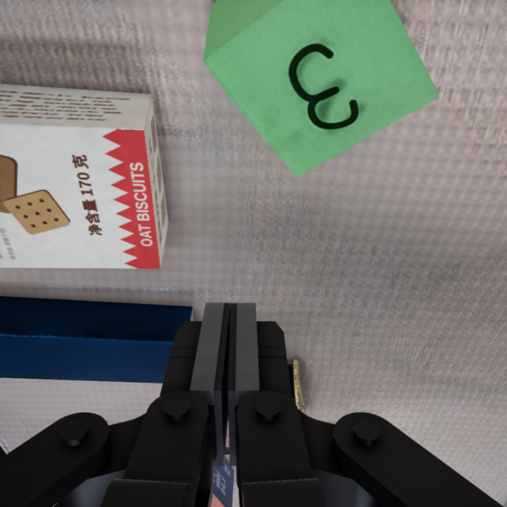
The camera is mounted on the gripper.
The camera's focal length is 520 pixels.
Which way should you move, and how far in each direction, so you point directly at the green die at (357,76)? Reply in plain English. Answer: Go 0.047 metres to the right and 0.054 metres up.
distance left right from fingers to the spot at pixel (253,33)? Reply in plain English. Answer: About 0.006 metres to the right, I think.
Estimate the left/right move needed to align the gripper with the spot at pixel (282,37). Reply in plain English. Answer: About 0.017 metres to the right, I think.
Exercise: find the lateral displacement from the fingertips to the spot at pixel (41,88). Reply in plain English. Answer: Around 0.107 metres to the left.
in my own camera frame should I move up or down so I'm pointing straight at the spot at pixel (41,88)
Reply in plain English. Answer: It has to go up to point at the spot at pixel (41,88).
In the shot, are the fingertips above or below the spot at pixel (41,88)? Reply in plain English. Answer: The fingertips appear below the spot at pixel (41,88) in the shot.
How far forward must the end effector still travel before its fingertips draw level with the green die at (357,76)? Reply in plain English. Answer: That'd be 0.101 metres.
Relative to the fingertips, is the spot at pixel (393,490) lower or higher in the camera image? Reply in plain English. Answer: In the camera image, the spot at pixel (393,490) appears lower than the fingertips.
